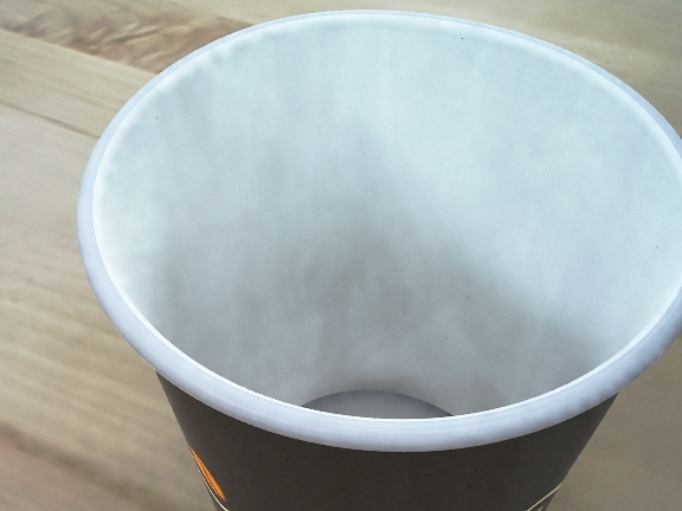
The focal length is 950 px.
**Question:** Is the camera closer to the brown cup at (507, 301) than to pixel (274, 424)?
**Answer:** no

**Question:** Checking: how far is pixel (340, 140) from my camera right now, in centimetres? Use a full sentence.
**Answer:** The camera is separated from pixel (340, 140) by 18.2 centimeters.

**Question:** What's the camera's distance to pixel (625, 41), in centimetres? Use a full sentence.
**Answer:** Pixel (625, 41) sits 34.9 centimeters from the camera.

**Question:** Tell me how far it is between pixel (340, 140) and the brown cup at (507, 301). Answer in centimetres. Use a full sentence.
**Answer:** The segment joining pixel (340, 140) and the brown cup at (507, 301) has a length of 4.7 centimeters.

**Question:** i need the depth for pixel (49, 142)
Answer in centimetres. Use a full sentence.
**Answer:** The camera sees pixel (49, 142) at a depth of 31.0 centimeters.

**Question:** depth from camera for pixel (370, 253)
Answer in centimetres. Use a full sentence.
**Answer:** The distance between the camera and pixel (370, 253) comes out to 20.1 centimeters.

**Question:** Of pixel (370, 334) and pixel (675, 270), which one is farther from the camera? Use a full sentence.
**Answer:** Comparing pixel (675, 270) with pixel (370, 334), the object at greater depth is pixel (370, 334).

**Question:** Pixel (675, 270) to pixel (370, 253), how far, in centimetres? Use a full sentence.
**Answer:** distance from pixel (675, 270) to pixel (370, 253) is roughly 8.2 centimeters

